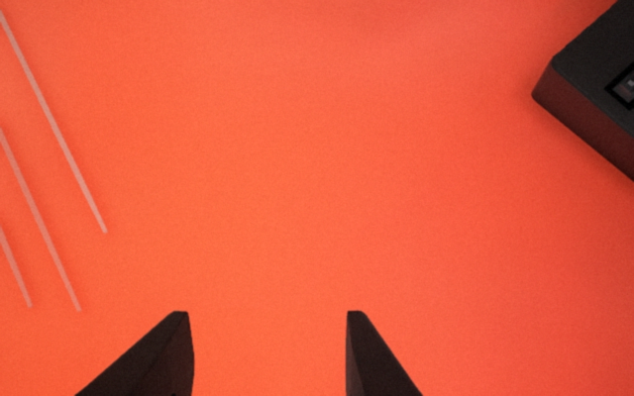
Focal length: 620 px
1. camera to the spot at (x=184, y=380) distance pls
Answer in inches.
4.4 inches
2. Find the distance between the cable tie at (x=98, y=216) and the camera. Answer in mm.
240 millimetres
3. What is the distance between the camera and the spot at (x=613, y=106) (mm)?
228 millimetres
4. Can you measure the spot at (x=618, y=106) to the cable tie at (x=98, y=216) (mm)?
199 millimetres
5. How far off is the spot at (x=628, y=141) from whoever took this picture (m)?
0.228 metres
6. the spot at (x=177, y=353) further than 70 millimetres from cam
yes
